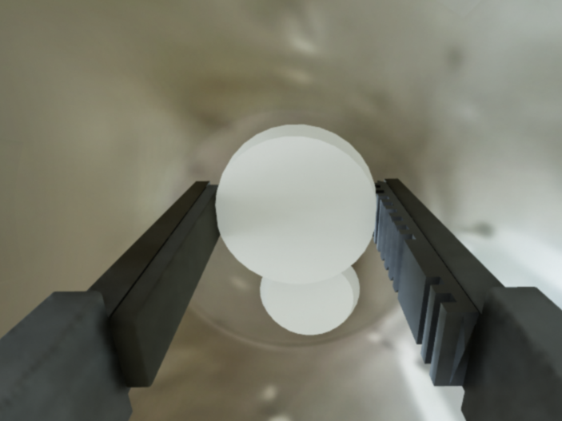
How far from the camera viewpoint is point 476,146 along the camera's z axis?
103 millimetres

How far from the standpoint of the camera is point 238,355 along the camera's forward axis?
14.2 cm

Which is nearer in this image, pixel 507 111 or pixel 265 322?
pixel 507 111

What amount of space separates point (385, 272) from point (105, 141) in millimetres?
97

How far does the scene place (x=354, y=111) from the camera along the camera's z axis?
109 millimetres

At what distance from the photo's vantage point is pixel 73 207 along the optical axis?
112mm

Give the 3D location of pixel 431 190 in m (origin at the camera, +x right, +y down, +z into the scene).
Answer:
(0.048, -0.006, 0.117)

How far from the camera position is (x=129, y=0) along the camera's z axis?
0.273 ft

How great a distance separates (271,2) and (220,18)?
13 millimetres

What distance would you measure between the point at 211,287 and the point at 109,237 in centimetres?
3.7

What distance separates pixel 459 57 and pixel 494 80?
0.034ft

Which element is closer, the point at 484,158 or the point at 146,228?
the point at 484,158

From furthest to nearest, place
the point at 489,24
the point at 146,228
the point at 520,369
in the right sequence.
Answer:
the point at 146,228 → the point at 489,24 → the point at 520,369

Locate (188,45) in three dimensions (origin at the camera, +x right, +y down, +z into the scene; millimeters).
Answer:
(-23, -41, 95)

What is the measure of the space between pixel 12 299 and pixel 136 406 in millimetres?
54

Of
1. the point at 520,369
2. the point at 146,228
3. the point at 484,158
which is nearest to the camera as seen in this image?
the point at 520,369

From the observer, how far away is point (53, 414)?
0.116 feet

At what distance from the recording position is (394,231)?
0.069 m

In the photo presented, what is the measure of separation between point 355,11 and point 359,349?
0.370ft

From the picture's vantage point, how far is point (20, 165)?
0.325 ft

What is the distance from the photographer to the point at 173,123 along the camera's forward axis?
11.0cm

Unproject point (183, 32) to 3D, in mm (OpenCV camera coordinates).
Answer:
(-23, -43, 92)

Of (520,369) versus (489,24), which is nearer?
(520,369)
